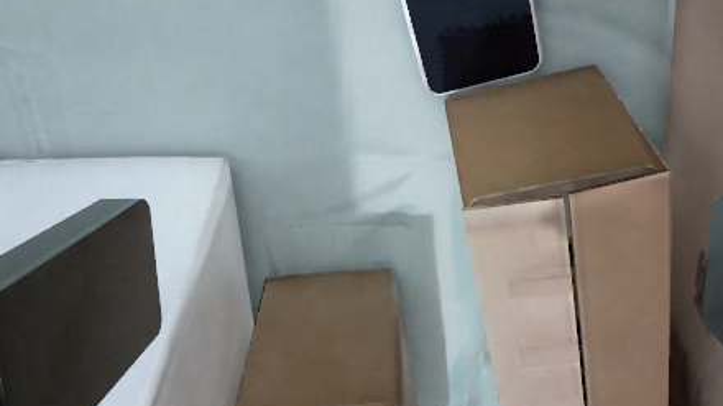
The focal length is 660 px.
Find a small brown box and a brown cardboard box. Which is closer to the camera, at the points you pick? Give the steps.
Small brown box: at (314, 324), depth ≈ 47.5 cm
Brown cardboard box: at (607, 390), depth ≈ 40.6 cm
Depths: 40.6 < 47.5
Closer to the camera: brown cardboard box
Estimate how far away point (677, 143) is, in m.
0.45
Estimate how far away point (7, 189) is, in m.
0.43
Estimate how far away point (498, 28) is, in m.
0.42
